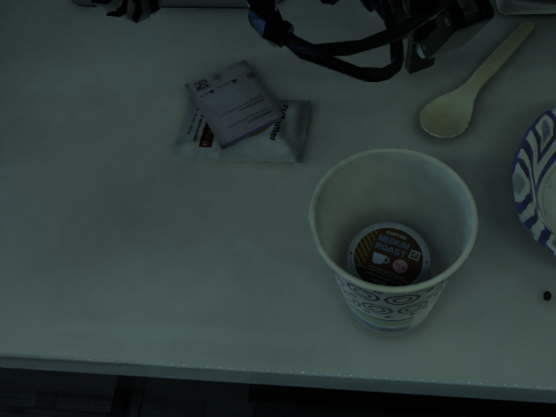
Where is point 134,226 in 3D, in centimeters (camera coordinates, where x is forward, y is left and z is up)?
(47.4, 11.3, -1.5)

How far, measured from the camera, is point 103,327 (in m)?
0.44

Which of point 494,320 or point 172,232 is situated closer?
point 494,320

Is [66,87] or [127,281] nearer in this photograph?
[127,281]

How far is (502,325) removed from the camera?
1.302 ft

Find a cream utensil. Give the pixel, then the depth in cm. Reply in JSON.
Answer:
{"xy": [455, 114], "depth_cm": 47.6}

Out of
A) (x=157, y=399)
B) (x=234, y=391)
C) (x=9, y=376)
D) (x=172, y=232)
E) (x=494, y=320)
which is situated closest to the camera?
(x=494, y=320)

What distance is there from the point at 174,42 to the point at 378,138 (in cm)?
22.1

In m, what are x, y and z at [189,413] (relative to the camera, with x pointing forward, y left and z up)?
(0.642, 0.095, -0.219)

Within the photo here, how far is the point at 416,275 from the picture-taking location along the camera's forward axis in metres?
0.36

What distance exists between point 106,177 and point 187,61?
133 millimetres

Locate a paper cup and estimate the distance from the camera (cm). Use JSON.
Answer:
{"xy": [419, 204], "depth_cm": 37.1}

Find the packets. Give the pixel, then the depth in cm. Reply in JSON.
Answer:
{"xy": [200, 137], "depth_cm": 49.9}

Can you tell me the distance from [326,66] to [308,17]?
34.4 cm

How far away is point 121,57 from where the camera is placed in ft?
1.85

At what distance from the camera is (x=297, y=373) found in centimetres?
40.2

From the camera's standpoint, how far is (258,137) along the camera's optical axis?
48.9cm

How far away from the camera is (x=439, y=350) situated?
1.297ft

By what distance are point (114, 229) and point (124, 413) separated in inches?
6.88

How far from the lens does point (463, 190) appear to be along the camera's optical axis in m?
0.32
